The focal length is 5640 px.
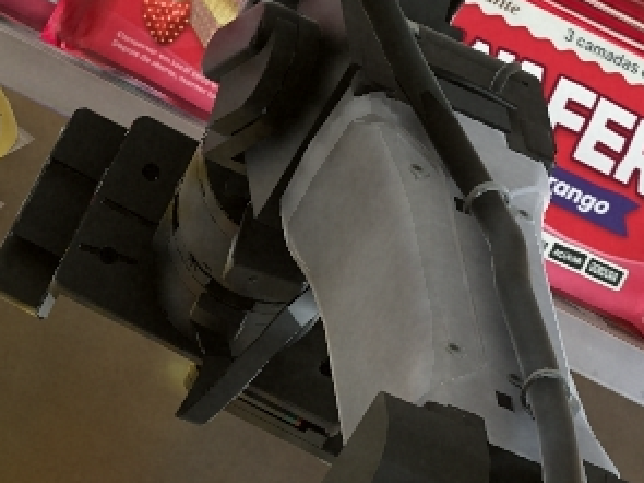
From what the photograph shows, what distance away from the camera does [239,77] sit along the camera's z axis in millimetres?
1589

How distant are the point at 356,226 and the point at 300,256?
0.106 ft

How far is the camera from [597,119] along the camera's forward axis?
1.870 m

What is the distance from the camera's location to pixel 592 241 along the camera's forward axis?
1857mm

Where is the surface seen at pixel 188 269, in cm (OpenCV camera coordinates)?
(-4.0, 0.9, 169.0)

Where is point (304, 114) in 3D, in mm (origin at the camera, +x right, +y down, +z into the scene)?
(-5, -35, 1568)

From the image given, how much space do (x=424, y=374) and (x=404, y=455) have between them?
5.8cm

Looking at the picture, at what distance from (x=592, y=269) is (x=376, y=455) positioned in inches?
19.06

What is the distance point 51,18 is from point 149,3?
3.2cm

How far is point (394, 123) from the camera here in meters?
1.533

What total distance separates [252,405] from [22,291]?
0.081m

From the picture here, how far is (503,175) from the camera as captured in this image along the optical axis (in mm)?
1538

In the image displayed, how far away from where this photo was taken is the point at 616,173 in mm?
1866

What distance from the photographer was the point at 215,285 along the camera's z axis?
1691 millimetres

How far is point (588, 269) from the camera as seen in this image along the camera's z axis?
6.079 ft

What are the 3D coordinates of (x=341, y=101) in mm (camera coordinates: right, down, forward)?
(5, -38, 1554)

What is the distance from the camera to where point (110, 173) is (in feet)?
5.720
